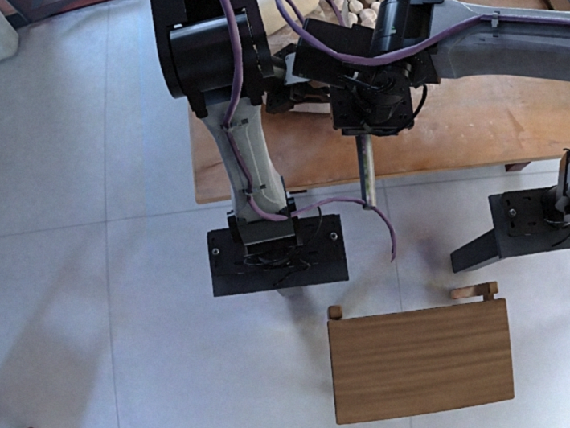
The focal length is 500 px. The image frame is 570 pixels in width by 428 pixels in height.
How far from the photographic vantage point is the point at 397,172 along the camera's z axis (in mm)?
796

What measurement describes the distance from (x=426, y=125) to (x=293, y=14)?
0.308 metres

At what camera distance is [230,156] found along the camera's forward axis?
0.496 meters

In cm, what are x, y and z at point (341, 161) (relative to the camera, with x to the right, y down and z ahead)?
(9.2, -8.6, 80.6)

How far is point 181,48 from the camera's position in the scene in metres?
0.388

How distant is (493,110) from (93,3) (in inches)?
54.15

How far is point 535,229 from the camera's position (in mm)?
714

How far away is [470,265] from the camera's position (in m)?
1.121

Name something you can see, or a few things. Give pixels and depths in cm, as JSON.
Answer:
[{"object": "low wooden stool", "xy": [419, 341], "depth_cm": 95.5}]

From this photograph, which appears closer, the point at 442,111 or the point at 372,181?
the point at 372,181

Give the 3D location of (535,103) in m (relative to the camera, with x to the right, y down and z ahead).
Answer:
(0.457, -0.205, 0.812)

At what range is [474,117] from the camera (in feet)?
2.663

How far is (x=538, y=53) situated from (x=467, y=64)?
6.7 centimetres

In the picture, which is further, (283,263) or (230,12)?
(283,263)

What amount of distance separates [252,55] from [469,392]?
82.9 centimetres

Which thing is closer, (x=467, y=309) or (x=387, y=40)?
(x=387, y=40)

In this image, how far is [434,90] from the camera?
826mm

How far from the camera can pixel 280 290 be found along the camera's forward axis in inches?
42.74
